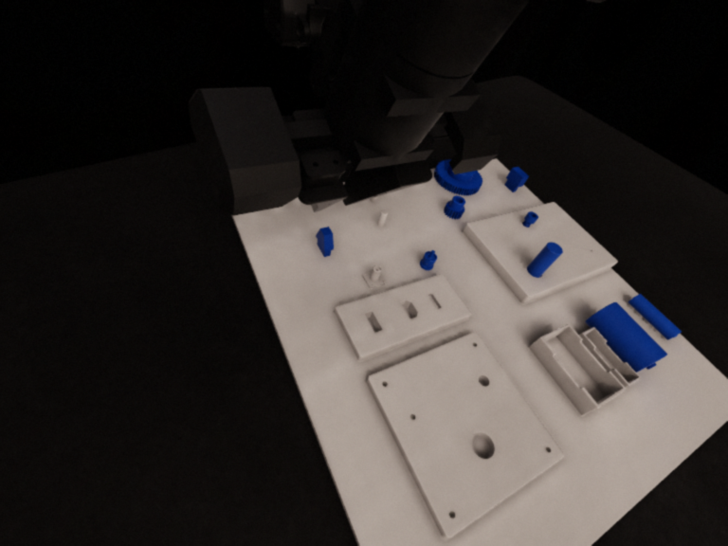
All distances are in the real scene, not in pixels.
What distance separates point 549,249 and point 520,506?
0.22 m

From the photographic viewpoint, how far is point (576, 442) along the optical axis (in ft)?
0.91

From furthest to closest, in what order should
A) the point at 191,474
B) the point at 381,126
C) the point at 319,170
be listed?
the point at 191,474
the point at 319,170
the point at 381,126

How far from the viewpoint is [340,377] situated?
0.892ft

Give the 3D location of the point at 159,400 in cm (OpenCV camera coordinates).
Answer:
(-14.0, 8.7, 24.4)

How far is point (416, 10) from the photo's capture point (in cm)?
12.4

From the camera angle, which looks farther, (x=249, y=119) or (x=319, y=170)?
(x=319, y=170)

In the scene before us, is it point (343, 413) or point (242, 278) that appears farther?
point (242, 278)

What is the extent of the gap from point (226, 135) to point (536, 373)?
11.75 inches

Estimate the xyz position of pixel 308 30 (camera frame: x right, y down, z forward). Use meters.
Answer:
(-0.028, -0.121, 0.178)

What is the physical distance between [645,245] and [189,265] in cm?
55.1

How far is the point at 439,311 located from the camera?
319 millimetres

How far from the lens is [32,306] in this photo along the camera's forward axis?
26.6 cm

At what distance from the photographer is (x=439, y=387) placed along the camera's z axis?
0.27 m

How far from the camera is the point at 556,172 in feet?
1.79

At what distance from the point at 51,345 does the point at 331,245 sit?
221 millimetres

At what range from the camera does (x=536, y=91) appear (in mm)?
741
